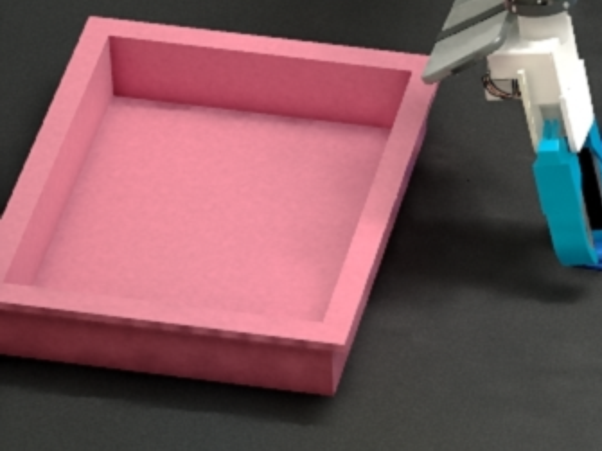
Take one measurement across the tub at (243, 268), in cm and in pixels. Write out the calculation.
True size ≈ 30.2 cm
Edges: (18, 180), (393, 227)
Size in pixels = √((393 - 18)² + (227 - 180)²) = 378 px
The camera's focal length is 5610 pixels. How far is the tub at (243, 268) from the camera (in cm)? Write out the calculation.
Depth = focal length × true size / size in pixels = 5610 × 30.2 / 378 = 448.2 cm
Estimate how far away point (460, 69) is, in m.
4.297
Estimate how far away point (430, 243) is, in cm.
446.3
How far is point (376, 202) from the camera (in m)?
4.398
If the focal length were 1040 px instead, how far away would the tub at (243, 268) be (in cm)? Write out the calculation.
Depth = focal length × true size / size in pixels = 1040 × 30.2 / 378 = 83.1 cm
